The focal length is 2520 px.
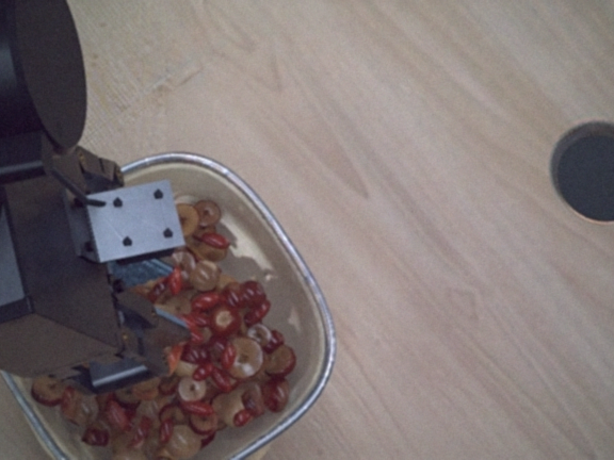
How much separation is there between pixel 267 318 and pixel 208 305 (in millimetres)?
48

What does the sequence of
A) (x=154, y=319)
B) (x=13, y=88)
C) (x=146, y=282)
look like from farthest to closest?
1. (x=146, y=282)
2. (x=154, y=319)
3. (x=13, y=88)

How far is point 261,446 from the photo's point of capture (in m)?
1.140

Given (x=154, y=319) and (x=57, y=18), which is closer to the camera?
(x=57, y=18)

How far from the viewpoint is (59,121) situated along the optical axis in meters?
0.731

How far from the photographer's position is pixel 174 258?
45.52 inches

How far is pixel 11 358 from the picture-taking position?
36.58 inches

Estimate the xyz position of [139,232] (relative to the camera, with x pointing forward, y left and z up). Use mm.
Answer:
(964, 64, -1)

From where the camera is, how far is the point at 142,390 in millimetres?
1142

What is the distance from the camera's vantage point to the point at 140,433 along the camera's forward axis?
1.141 metres

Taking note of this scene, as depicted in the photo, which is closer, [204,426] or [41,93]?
[41,93]

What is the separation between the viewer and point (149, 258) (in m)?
0.976

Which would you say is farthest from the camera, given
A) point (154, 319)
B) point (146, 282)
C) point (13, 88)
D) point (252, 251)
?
point (252, 251)

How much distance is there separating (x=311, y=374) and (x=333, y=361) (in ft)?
0.041

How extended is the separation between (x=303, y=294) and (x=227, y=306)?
0.120 ft

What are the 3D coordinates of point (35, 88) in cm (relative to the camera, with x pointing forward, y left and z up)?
(71.7, 7.7, 4.0)

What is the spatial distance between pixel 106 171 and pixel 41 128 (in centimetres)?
30.6

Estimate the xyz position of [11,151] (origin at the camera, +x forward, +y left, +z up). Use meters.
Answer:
(0.716, 0.084, 0.022)

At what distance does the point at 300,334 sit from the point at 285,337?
11mm

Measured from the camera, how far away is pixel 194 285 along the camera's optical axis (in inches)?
45.59

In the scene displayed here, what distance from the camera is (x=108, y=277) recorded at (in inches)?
38.59

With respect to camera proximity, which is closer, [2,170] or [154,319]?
[2,170]

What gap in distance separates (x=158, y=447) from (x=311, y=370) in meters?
0.079
